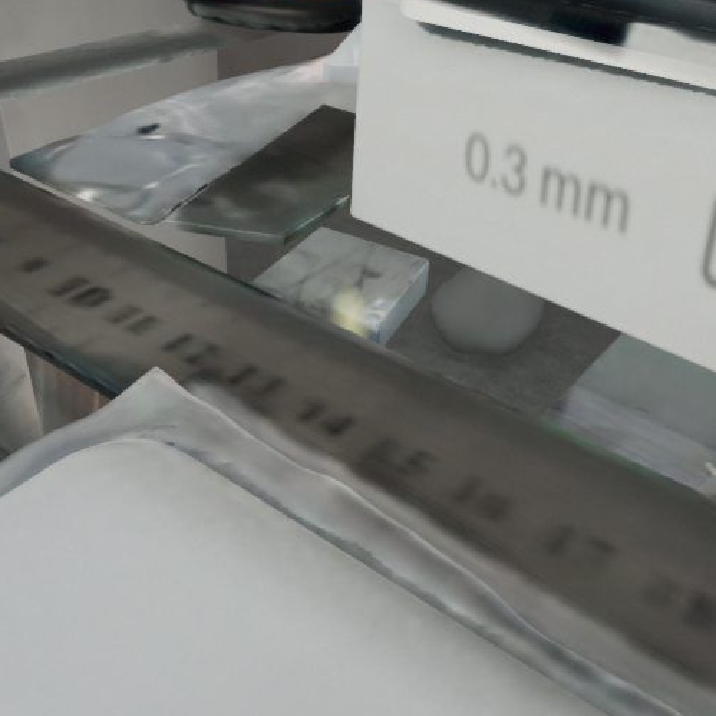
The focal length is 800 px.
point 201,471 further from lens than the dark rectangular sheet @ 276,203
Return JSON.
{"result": false}
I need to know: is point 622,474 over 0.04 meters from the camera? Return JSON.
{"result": true}
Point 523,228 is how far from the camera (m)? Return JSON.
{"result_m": 0.110}
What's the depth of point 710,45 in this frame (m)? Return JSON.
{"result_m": 0.085}
